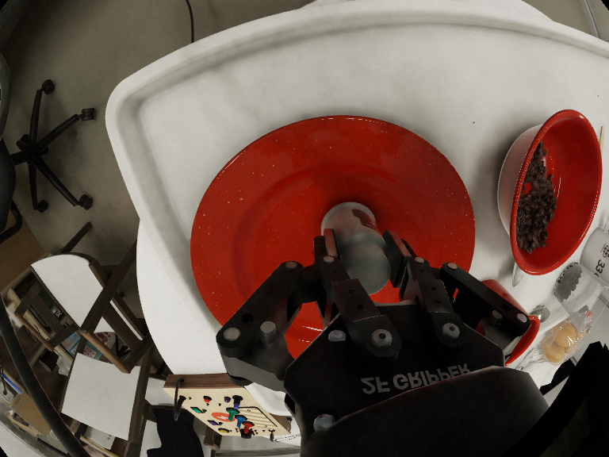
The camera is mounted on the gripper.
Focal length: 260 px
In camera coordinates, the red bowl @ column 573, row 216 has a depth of 176mm.
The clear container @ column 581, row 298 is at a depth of 199mm.
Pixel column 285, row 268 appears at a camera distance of 120mm.
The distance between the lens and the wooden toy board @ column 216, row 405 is 317mm.
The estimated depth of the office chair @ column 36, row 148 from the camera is 658mm.
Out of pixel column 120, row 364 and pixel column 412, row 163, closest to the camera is pixel column 412, row 163.
